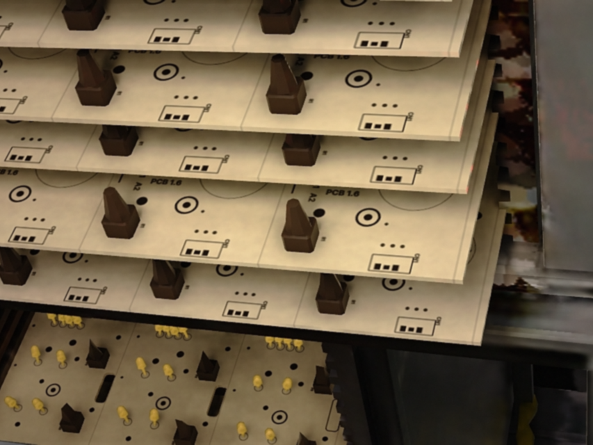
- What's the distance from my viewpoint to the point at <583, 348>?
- 41.5 cm
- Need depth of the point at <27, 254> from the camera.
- 42.5 cm
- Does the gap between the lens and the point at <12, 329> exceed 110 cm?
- Nope
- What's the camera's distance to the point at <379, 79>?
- 33.2 cm
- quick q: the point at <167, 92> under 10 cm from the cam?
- Nope
